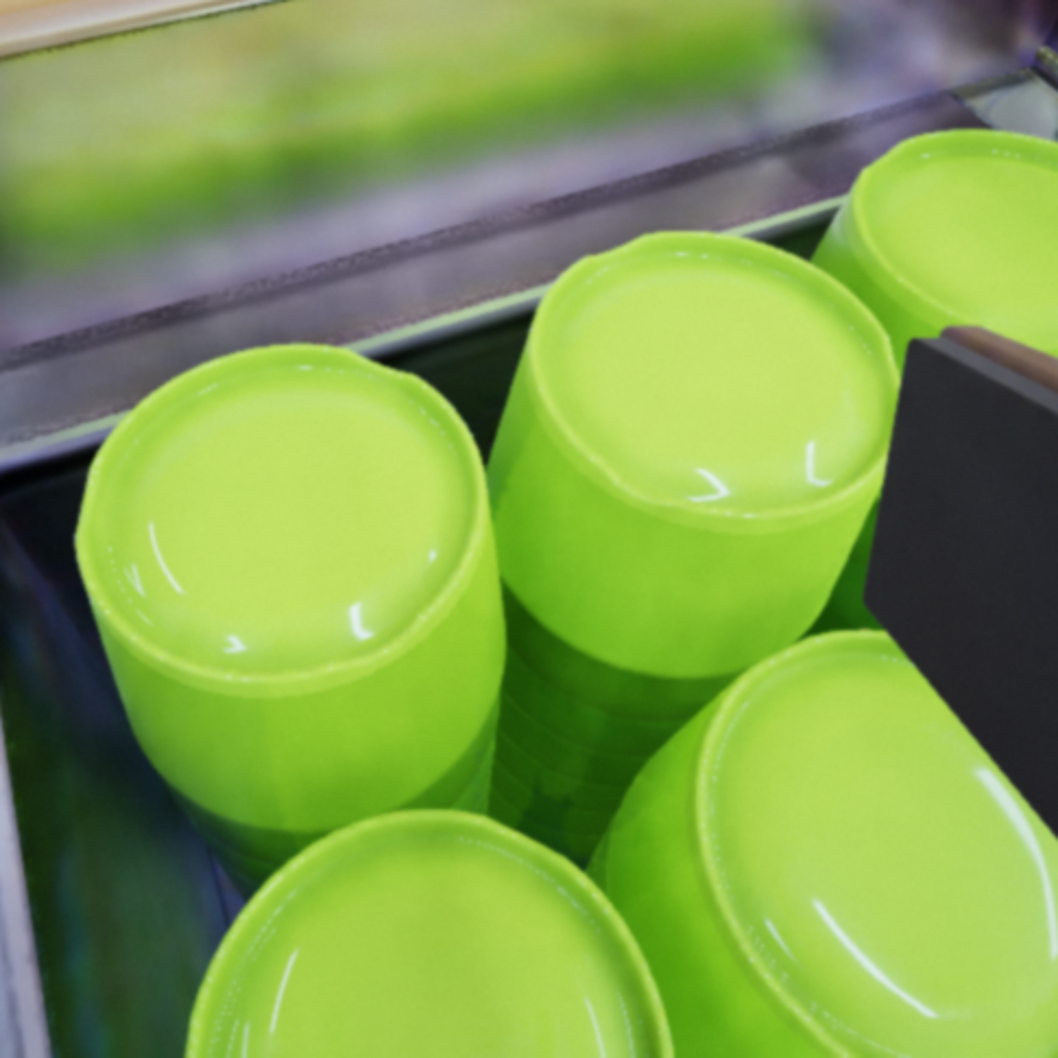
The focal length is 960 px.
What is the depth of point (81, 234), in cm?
26.2
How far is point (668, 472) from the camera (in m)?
0.223
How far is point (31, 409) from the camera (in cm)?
26.8
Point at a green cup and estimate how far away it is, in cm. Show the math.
Pixel: (371, 609)
Edge pixels: (104, 648), (492, 525)
Size in pixels = √((492 - 104)² + (648 - 525)²) = 407 px
Real size ≈ 8.8 cm
Depth = focal length × real size / size in pixels = 960 × 8.8 / 407 = 20.8 cm
